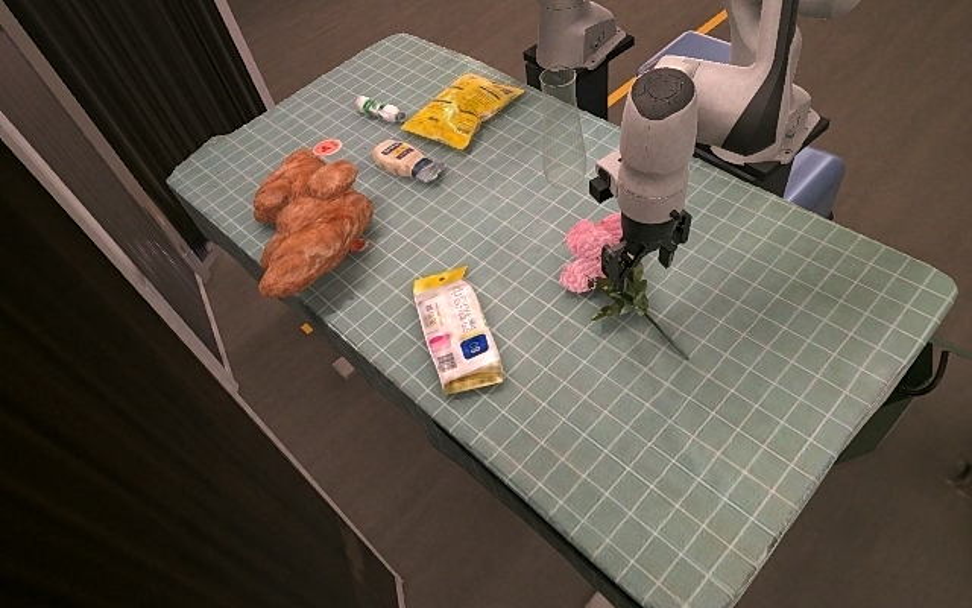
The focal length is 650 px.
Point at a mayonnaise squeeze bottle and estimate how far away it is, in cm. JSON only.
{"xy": [404, 155], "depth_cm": 134.4}
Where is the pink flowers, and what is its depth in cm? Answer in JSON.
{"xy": [585, 237], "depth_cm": 104.7}
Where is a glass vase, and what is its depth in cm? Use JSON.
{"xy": [568, 154], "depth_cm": 120.1}
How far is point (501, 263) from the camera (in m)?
1.178
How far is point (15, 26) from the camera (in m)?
1.570
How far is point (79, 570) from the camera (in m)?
0.496
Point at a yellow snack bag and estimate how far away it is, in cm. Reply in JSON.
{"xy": [473, 90], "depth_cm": 144.7}
